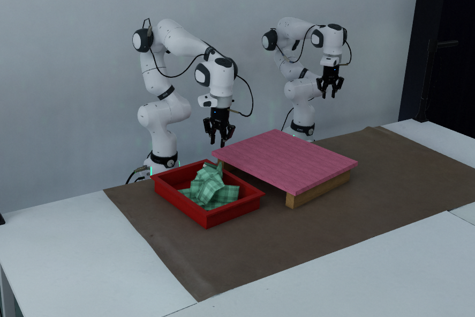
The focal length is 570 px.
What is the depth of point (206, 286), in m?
1.781
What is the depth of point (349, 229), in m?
2.143
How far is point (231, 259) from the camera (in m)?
1.933
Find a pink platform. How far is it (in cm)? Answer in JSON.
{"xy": [317, 166], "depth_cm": 243.9}
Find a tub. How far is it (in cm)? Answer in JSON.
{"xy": [170, 193], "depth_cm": 225.9}
